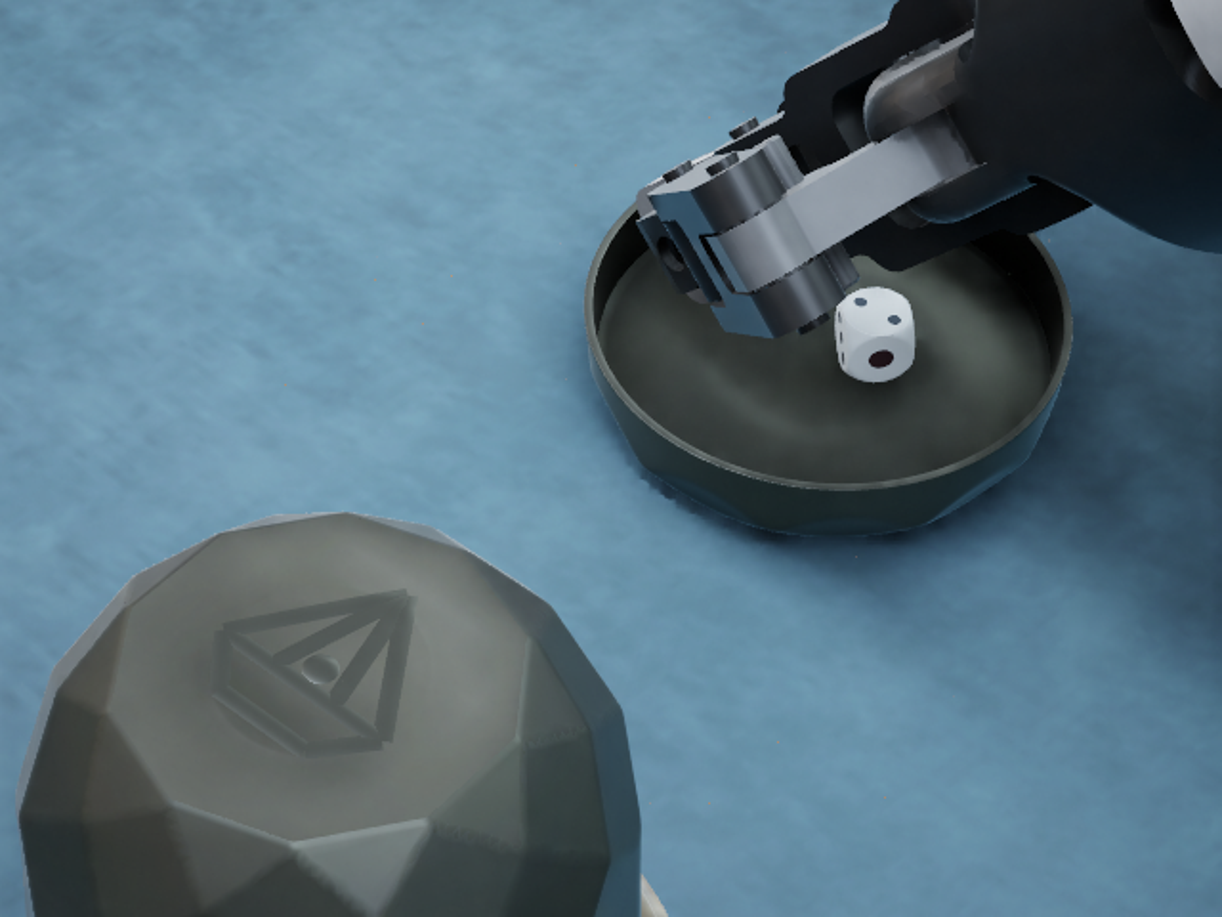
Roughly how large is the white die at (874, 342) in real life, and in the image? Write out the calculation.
True size ~ 1.6 cm
Endpoints: (874, 286), (874, 381)
Size in the image = 381 - 286 = 95 px
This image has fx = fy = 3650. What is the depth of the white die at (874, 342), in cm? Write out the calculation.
Depth = focal length * true size / size in the image = 3650 * 1.6 / 95 = 61.5 cm
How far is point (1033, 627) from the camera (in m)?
0.590
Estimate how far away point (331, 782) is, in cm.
39.7
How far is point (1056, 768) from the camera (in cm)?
57.1
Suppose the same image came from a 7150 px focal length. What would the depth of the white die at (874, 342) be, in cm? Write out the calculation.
Depth = focal length * true size / size in the image = 7150 * 1.6 / 95 = 120.4 cm
